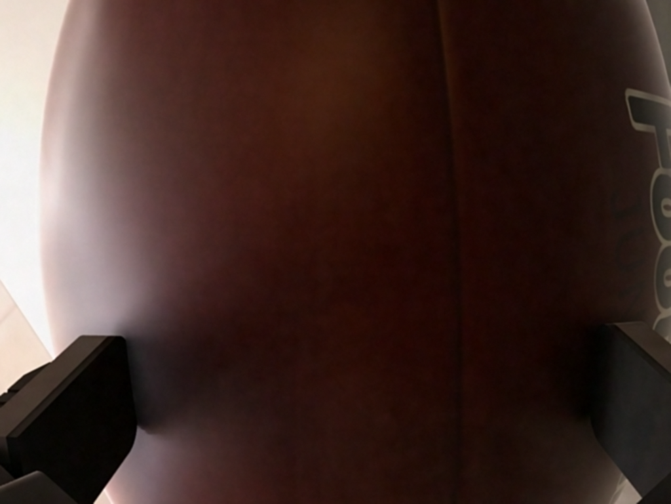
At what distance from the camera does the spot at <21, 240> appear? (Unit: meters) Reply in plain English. Measured from the camera, the spot at <21, 240> is 0.376 meters away.
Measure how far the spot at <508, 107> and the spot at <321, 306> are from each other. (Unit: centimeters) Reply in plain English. The straight-line distance between the spot at <508, 107> and the spot at <321, 306> is 4.3 centimeters.
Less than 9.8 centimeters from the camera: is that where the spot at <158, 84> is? No
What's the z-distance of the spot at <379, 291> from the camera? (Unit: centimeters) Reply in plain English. The spot at <379, 291> has a depth from the camera of 12.4 centimeters.
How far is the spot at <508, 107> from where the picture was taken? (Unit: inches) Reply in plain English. The range from the camera to the spot at <508, 107> is 4.9 inches.
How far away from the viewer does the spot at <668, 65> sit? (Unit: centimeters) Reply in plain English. The spot at <668, 65> has a depth from the camera of 22.2 centimeters.
